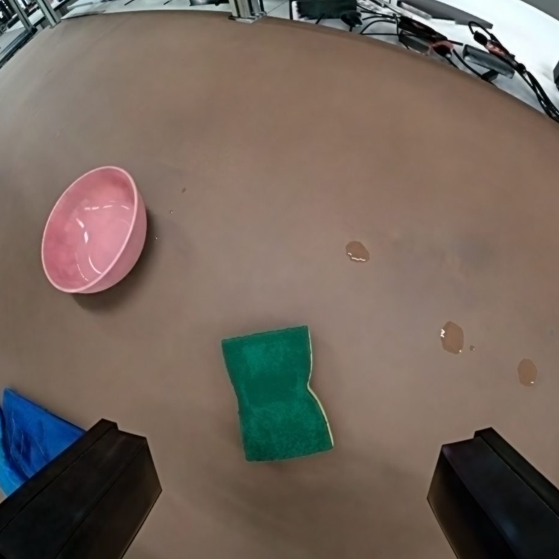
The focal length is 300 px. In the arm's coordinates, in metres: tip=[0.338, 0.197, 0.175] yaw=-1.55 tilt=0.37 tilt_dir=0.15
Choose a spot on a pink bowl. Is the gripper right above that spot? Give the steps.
Pink bowl: at (95, 210)
Where the gripper would land: (313, 391)
Offset right in the picture ≈ -0.253 m
Offset up in the picture ≈ 0.171 m
Picture right, in the arm's axes = (cos(yaw), sin(yaw)) = (cos(-1.55), sin(-1.55)) = (0.021, -1.000)
Picture up, in the arm's axes = (-sin(yaw), cos(yaw)) = (1.000, 0.021)
Move = offset right * picture right + offset up * picture up = -0.253 * (0.021, -1.000) + 0.171 * (1.000, 0.021) = (0.166, 0.257) m
Target = tip + move = (0.338, 0.197) + (0.166, 0.257) = (0.504, 0.454) m
Length of the move = sqrt(0.166^2 + 0.257^2) = 0.306 m
Lined up (within 0.02 m)? 0.306 >= 0.02, so no
